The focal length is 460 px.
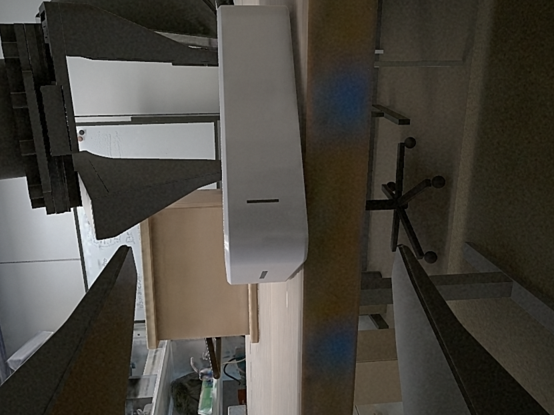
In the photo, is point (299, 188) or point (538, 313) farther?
point (538, 313)

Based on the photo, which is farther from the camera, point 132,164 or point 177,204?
point 177,204

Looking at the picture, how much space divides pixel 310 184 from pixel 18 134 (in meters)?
0.13

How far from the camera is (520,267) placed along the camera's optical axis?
1.44 m

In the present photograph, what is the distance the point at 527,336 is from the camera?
56.09 inches

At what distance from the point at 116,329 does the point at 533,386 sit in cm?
161.1

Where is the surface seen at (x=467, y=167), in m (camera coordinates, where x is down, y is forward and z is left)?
(-0.151, 1.723, -0.714)

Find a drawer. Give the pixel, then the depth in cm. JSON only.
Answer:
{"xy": [215, 366], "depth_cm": 48.6}

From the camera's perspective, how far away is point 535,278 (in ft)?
4.49

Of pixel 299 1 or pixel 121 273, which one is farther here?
pixel 299 1

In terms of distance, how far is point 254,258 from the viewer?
0.481ft

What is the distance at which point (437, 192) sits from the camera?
197.6cm

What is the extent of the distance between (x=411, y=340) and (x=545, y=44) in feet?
4.75

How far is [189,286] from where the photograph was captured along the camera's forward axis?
45.5cm

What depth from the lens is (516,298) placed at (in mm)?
1417

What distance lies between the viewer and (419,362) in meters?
0.11

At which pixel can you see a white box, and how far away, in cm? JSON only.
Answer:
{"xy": [263, 233], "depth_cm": 14.4}

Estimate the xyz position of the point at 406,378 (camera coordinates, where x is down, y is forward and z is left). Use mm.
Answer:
(44, 119, -33)

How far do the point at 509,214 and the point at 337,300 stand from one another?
4.874 feet
